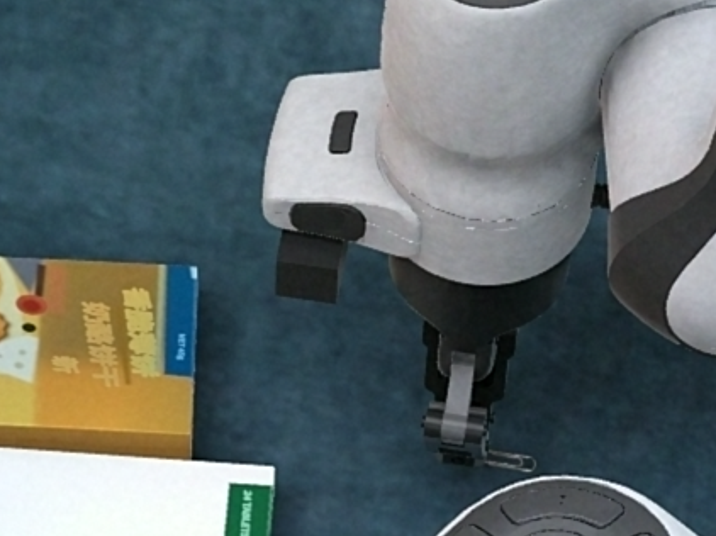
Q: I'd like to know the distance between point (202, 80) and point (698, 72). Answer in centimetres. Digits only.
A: 44
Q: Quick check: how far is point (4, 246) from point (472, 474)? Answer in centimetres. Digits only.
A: 24
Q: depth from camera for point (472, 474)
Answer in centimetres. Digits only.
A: 198
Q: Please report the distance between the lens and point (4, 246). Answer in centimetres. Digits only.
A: 203
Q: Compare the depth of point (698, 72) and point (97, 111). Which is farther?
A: point (97, 111)
